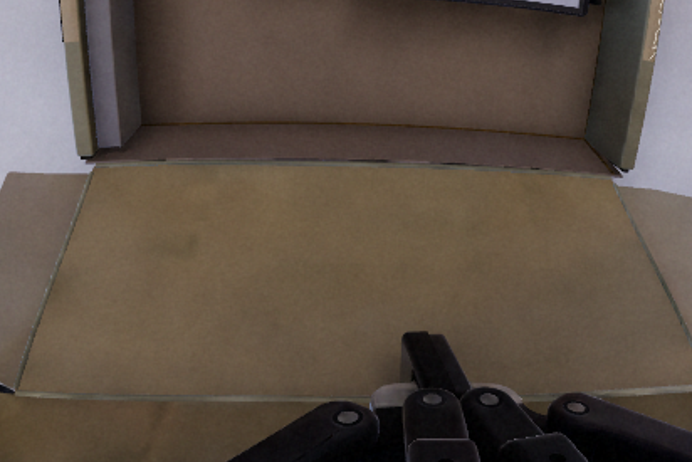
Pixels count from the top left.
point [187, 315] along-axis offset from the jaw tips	4.3 centimeters.
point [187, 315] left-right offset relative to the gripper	7.3 centimeters left.
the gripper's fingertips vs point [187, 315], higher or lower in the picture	Lower.
